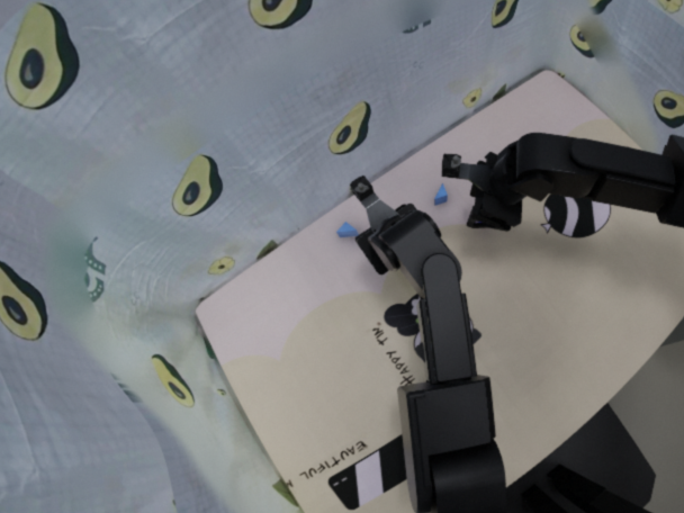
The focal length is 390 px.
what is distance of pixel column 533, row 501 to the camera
Maybe 81.3 cm.
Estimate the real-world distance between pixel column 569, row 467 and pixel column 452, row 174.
Approximately 98.0 cm.
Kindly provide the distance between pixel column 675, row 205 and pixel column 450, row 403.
Just about 37.7 cm.
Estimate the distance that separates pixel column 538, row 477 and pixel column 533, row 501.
Approximately 12.8 cm.
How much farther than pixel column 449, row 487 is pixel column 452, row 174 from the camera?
The gap is 14.2 cm.
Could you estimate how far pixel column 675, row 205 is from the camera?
36.6 cm, roughly.
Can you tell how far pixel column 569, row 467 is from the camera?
90.8 cm from the camera.
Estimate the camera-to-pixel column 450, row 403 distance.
Estimated at 40.8 cm.
